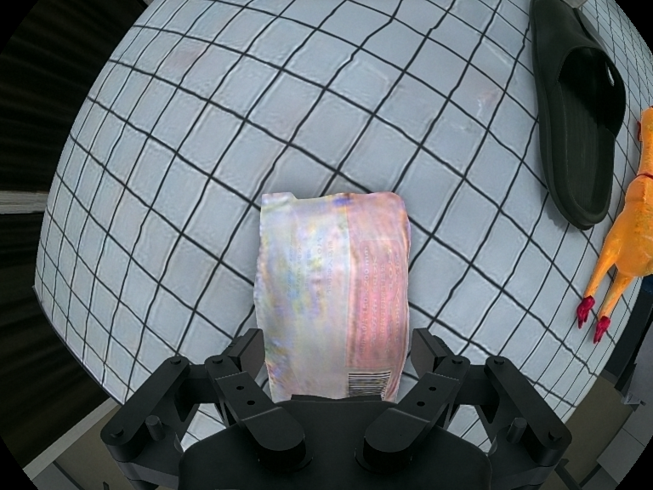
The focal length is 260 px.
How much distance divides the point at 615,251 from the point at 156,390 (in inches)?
13.63

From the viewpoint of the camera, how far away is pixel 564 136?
0.405 ft

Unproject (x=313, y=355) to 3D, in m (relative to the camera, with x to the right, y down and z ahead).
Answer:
(-0.008, 0.067, 0.150)

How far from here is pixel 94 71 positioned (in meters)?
0.268

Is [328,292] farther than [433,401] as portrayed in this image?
Yes

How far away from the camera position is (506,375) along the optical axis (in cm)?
7.4

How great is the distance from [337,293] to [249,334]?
0.054 m

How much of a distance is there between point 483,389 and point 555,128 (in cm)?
19.5

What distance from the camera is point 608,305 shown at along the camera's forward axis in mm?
153

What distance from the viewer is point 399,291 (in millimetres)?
148

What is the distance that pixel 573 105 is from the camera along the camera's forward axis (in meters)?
0.136

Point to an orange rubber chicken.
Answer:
(617, 249)

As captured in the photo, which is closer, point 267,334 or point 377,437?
point 377,437

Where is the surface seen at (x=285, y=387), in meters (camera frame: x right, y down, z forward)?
(-0.028, 0.098, 0.159)

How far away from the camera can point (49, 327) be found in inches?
11.24

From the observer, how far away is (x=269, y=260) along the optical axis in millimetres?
150

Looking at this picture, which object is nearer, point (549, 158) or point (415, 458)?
point (415, 458)

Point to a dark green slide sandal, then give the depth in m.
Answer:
[567, 82], 0.134 m

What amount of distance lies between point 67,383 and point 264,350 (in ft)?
1.809
